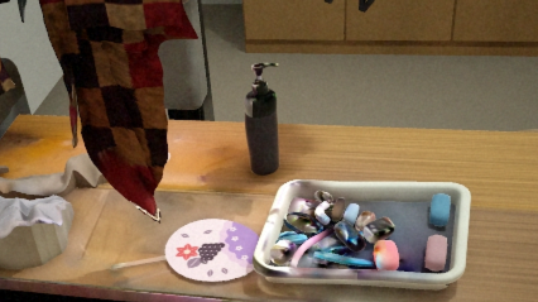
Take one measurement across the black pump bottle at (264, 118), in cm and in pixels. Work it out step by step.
True size ≈ 6.3 cm
Opposite edges: (245, 119), (277, 118)
Apparent size = √((277 - 245)² + (119 - 118)²) = 32 px
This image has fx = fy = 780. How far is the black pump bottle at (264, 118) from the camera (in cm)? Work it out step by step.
Distance from the camera = focal length · true size / apparent size = 780 · 6.3 / 32 = 153.6 cm
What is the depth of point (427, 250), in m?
1.261
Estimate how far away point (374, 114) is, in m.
3.185
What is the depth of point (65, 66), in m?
1.105
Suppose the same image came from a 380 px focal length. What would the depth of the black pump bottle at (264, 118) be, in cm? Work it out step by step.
Distance from the camera = focal length · true size / apparent size = 380 · 6.3 / 32 = 74.8 cm
